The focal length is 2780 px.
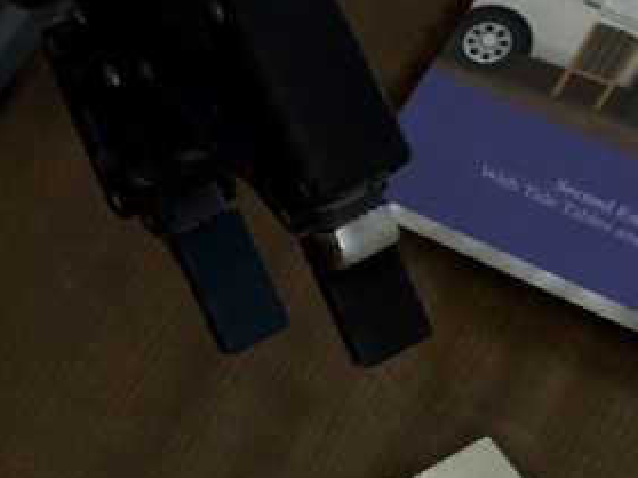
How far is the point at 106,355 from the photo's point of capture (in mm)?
866

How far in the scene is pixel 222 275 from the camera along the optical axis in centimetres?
77.4

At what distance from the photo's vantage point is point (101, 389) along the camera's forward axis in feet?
2.815

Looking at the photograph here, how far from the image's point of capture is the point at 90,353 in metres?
0.866

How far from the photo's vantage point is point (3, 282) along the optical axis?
0.884 metres

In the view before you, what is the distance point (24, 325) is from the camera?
0.872m

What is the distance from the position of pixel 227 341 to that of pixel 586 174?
16.2cm

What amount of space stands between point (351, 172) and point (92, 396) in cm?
22.1

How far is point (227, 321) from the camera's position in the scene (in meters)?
0.774

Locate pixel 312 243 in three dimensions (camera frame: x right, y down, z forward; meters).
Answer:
(-0.002, 0.001, 0.685)

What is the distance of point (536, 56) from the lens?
0.909 m

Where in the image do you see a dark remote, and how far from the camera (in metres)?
(17, 35), 0.936 metres

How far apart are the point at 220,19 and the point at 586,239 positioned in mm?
240

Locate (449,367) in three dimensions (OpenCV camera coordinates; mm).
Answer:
(41, 40, 870)

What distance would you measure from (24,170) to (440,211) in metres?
0.140
